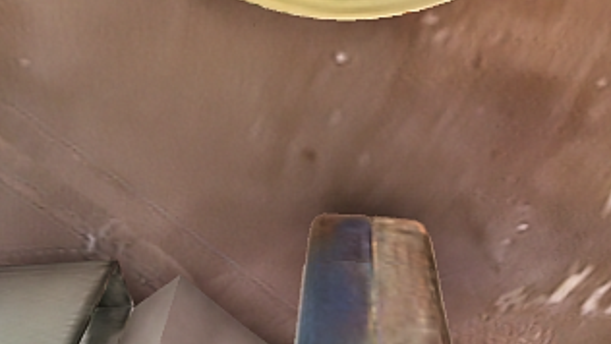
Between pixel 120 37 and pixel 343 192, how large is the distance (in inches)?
2.55

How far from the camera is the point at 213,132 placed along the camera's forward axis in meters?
0.150

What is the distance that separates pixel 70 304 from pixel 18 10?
0.243 feet

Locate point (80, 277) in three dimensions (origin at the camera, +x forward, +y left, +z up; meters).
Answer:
(0.172, 0.059, -0.027)

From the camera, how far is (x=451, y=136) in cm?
14.5

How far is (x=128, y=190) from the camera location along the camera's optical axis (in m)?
0.162

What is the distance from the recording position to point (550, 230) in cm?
16.1

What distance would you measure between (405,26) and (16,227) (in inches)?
4.59

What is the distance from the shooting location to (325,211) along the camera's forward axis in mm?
162

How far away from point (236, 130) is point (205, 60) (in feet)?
0.063

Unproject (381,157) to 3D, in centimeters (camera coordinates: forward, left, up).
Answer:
(15.0, -1.9, 0.4)

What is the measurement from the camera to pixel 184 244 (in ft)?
0.565

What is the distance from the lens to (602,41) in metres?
0.128

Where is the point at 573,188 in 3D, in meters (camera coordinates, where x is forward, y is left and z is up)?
(0.152, -0.068, -0.004)

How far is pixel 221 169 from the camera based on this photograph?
15.6 cm

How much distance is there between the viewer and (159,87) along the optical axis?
0.144 m

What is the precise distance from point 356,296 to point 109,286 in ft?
0.288
